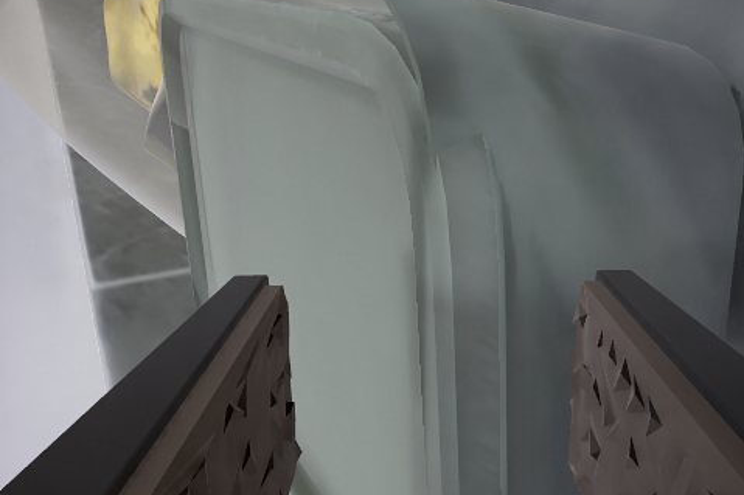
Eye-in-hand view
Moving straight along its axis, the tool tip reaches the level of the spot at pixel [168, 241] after 347 mm.
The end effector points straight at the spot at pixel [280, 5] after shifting 29 mm left and 48 mm up.
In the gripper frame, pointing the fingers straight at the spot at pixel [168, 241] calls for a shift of 161 mm left and 69 mm down.
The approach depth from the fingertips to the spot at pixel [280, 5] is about 65 mm.
